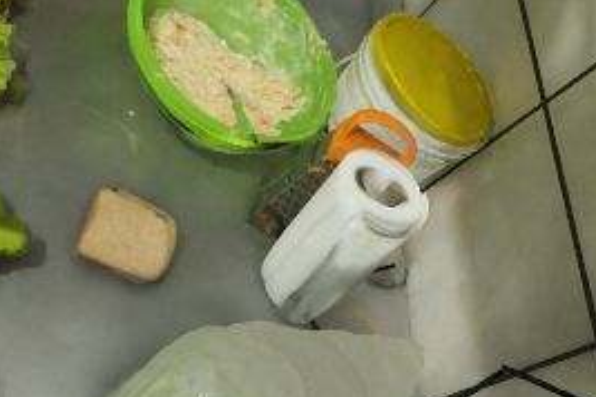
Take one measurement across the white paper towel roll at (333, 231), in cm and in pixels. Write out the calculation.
Actual size ~ 9.8 cm
Edge pixels: (305, 203), (375, 272)
Size in pixels = sqrt((375 - 305)**2 + (272 - 203)**2) = 98 px
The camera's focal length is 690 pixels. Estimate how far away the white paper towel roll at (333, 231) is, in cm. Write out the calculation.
Distance from the camera = focal length * actual size / size in pixels = 690 * 9.8 / 98 = 69.0 cm
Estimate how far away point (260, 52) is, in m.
0.90
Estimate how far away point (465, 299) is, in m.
0.83
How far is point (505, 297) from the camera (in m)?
0.78
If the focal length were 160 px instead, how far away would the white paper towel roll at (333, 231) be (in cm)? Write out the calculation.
Distance from the camera = focal length * actual size / size in pixels = 160 * 9.8 / 98 = 16.0 cm
